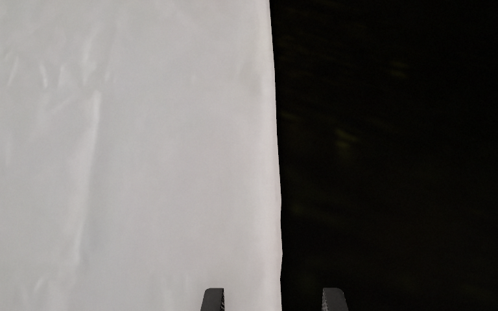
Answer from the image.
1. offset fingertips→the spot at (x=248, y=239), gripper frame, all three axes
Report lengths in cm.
Left 1.2 cm; up 0.5 cm; forward 4.7 cm
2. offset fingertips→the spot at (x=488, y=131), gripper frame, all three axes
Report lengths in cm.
Right 12.4 cm; up 5.1 cm; forward 9.3 cm
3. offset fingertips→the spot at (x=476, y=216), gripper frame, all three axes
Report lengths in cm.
Right 10.7 cm; up 1.4 cm; forward 5.8 cm
